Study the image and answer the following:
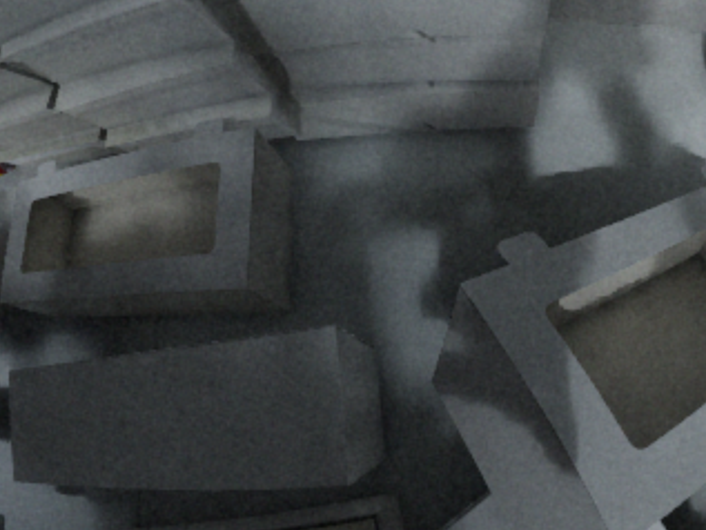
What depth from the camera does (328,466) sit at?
9.92 inches

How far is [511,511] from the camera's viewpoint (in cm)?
21.8

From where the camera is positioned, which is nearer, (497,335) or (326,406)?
(497,335)

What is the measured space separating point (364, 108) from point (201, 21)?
0.15m

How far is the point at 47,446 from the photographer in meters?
0.29

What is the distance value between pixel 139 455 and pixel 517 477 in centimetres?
21.5

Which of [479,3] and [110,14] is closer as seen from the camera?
[110,14]

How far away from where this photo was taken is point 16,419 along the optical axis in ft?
0.99

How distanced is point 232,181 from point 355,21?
0.459 ft

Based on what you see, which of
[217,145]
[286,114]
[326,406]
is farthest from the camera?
[286,114]

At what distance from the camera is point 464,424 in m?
0.25

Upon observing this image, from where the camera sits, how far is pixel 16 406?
306mm

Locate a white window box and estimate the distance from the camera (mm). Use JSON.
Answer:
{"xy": [157, 252], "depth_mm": 359}

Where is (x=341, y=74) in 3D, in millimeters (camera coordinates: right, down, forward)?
(-4, -144, 374)

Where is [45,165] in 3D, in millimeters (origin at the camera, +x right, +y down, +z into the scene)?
(-278, -100, 410)

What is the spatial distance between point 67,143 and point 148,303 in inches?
7.63

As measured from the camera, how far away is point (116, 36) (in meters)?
0.29

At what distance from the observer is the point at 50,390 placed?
30.1cm
